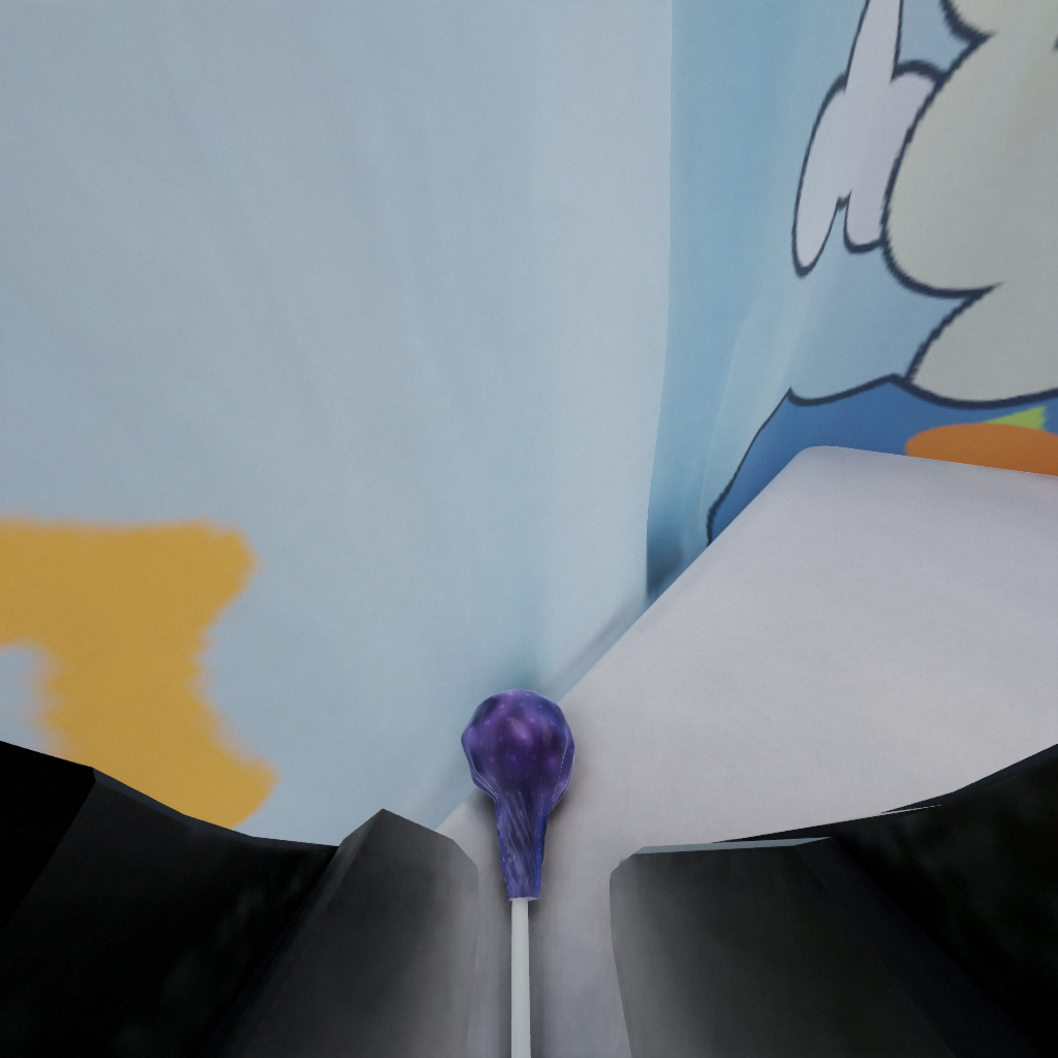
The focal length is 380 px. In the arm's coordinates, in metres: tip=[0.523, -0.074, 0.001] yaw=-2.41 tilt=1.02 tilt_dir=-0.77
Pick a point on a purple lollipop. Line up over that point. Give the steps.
Purple lollipop: at (501, 739)
Spot straight below the gripper: (554, 923)
Offset right in the picture ~ -0.008 m
Offset up in the picture ~ 0.025 m
Picture right, in the arm's axes = (cos(yaw), sin(yaw)) = (cos(-2.41), sin(-2.41)) = (-0.744, -0.668)
Picture up, in the arm's axes = (-sin(yaw), cos(yaw)) = (0.668, -0.744)
Move = offset right * picture right + offset up * picture up = -0.008 * (-0.744, -0.668) + 0.025 * (0.668, -0.744) = (0.023, -0.013) m
New position = tip + move = (0.523, -0.074) + (0.023, -0.013) = (0.546, -0.087) m
Length of the move = sqrt(0.023**2 + (-0.013)**2) = 0.026 m
Lined up before moving (within 0.02 m)? 0.026 >= 0.02, so no
